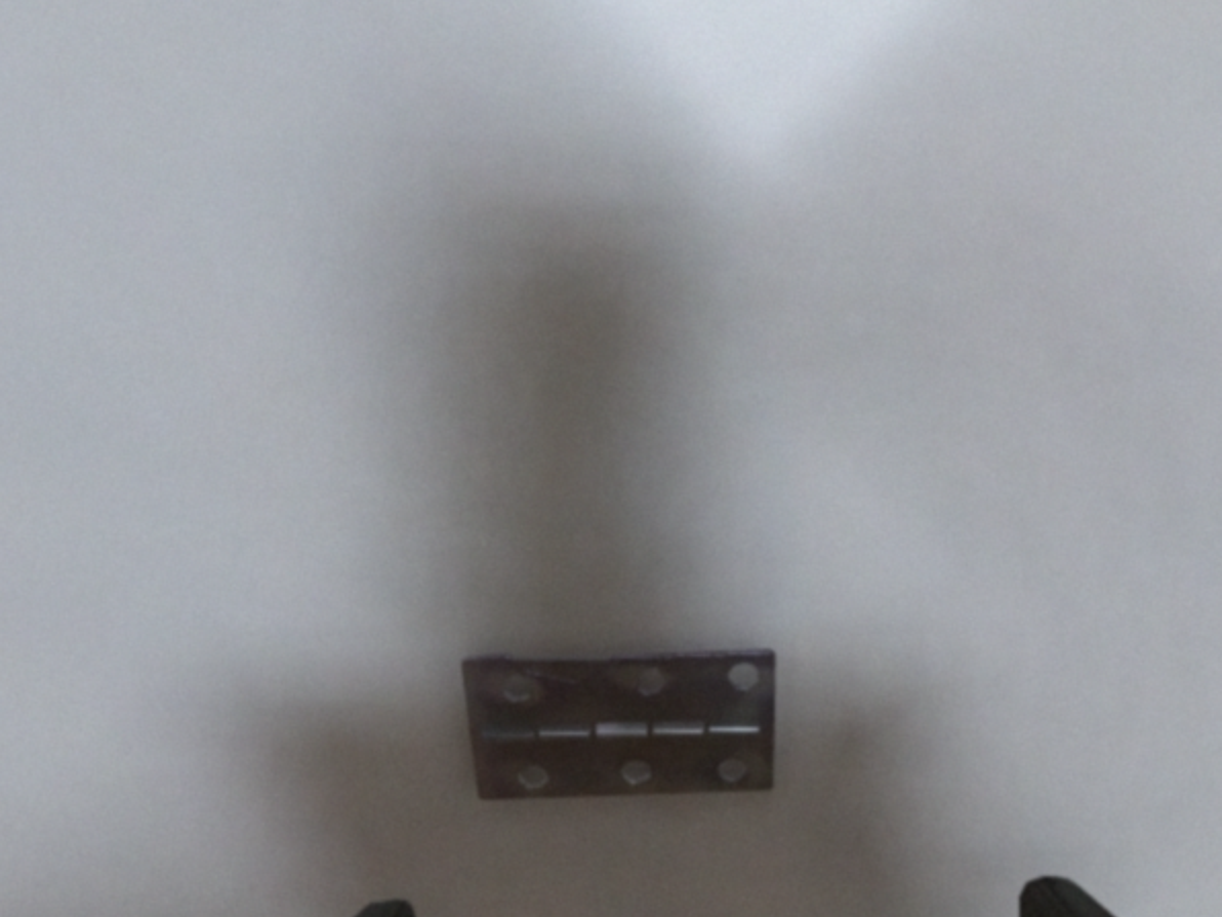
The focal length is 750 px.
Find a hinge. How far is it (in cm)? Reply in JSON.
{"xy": [573, 694], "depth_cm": 13.3}
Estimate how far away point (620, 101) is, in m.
0.10
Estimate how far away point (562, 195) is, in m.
0.10
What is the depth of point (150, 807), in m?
0.14
